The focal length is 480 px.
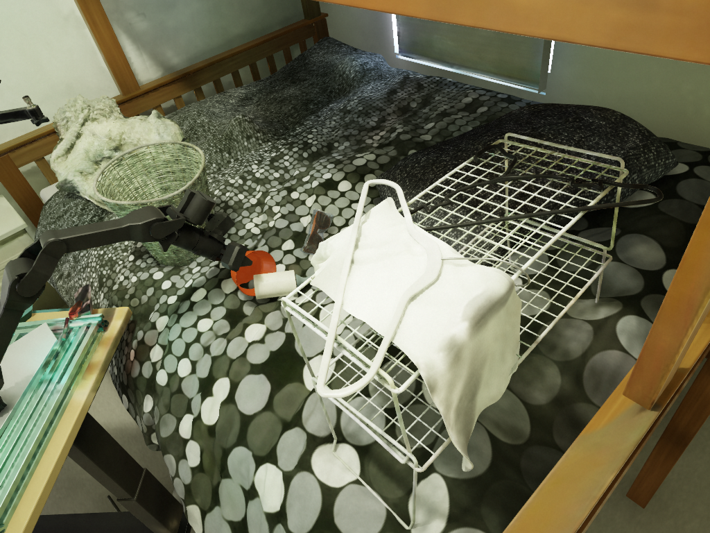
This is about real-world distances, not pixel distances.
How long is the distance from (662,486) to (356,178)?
4.364 feet

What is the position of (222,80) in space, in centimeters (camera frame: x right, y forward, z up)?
(-66.4, 240.7, 93.5)

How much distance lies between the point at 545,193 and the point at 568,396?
0.503m

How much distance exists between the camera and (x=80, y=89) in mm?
2011

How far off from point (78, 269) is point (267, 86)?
3.907 ft

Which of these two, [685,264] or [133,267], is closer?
[685,264]

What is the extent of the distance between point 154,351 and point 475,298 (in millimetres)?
888

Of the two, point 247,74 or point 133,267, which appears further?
point 247,74

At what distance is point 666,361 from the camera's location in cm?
63.4

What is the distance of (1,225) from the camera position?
1.796m

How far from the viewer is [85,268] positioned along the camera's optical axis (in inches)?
59.36

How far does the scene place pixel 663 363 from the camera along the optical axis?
639mm

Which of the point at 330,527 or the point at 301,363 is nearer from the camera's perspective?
the point at 330,527

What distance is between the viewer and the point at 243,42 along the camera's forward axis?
239.2cm

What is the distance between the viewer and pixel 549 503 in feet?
2.088

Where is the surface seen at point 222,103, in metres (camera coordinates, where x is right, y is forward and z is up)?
(-0.573, 2.068, 0.702)

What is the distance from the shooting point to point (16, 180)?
70.79 inches

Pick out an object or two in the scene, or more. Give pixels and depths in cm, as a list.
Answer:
- white wire shelf rack (430, 460): 67.3 cm
- wicker basket (193, 184): 118.9 cm
- white hanger (431, 266): 65.9 cm
- white cloth (455, 320): 58.7 cm
- black hanger (496, 180): 81.5 cm
